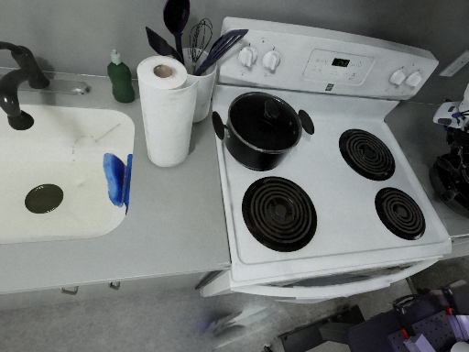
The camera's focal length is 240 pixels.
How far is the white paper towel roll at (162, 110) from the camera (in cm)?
52.6
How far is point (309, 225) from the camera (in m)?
0.70
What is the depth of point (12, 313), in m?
1.16
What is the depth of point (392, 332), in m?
0.78
